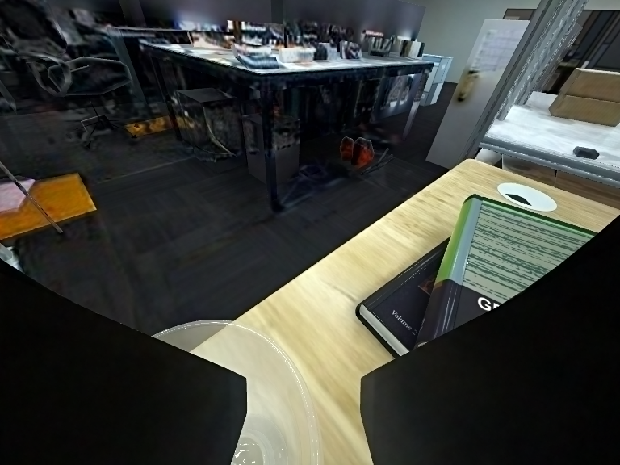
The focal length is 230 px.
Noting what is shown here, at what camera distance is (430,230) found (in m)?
0.342

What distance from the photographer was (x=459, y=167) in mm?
507

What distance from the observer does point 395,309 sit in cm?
21.1

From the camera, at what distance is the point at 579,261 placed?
1.6 cm

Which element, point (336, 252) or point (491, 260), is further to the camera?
point (336, 252)

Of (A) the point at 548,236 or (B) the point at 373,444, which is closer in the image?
(B) the point at 373,444

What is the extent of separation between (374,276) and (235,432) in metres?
0.235

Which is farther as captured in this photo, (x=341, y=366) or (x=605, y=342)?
(x=341, y=366)

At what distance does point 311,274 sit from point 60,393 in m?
0.255

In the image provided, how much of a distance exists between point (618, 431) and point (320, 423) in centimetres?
20.6

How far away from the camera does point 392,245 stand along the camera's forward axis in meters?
0.315

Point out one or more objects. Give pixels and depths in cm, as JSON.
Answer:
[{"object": "carton", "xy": [596, 82], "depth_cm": 84.9}]

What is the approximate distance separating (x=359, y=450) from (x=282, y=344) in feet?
0.306

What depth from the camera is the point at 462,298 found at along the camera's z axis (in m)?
0.186

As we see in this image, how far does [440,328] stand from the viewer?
6.54 inches

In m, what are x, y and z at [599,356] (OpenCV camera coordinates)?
(0.018, 0.008, 0.014)

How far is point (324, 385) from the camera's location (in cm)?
18.9

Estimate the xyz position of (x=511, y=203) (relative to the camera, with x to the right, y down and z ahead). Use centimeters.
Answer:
(36.4, -5.3, 41.0)
